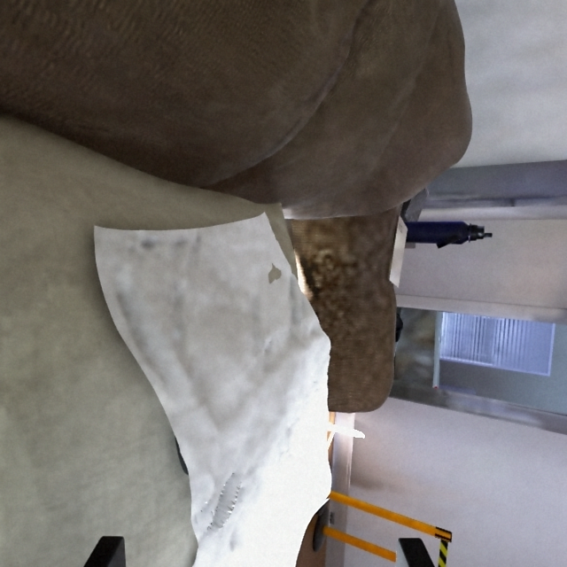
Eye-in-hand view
Prompt: lateral delta fingertips to the white towel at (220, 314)
A) 1.4 inches left
B) 1.4 inches right
Response: A)

Prompt: So is the point at (94, 264) closer to the fingertips, or the point at (29, 441)?
A) the point at (29, 441)
B) the point at (94, 264)
Response: A)

Prompt: Left or right of the gripper: the point at (157, 424)?
A) right
B) left
Response: B)

Prompt: remaining end effector advance to the white towel?
A) 12.4 inches
B) 4.7 inches
C) 7.7 inches
Response: B)

Prompt: Would moving the gripper 2 inches in its pointing direction leave it still before the point at (157, 424)?
A) No
B) Yes
Response: B)

Prompt: In this wrist-cam shot, should you move up or down to point straight at the white towel?
A) up
B) down
Response: A)

